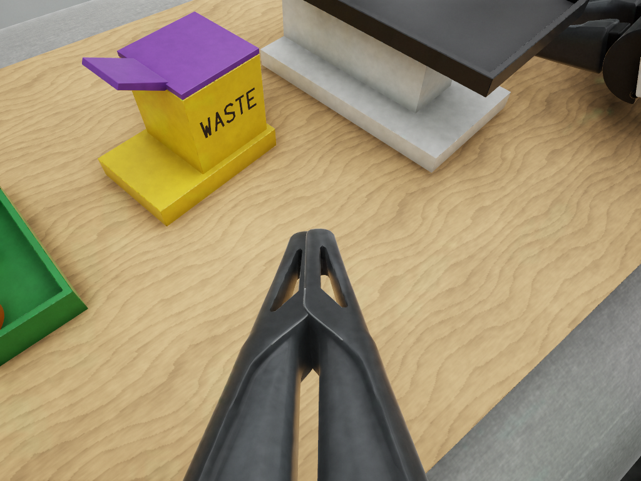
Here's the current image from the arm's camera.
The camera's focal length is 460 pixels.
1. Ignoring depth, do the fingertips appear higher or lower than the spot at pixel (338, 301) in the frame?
higher
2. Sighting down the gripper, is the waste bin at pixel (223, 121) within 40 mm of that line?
nope
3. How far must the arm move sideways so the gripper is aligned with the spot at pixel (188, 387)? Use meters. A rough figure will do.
0.05 m left
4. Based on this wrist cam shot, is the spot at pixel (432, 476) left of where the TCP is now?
nope
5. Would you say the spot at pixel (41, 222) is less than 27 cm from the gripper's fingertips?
yep
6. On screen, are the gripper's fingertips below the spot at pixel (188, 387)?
nope
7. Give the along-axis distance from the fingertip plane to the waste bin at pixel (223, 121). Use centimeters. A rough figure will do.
roughly 12 cm
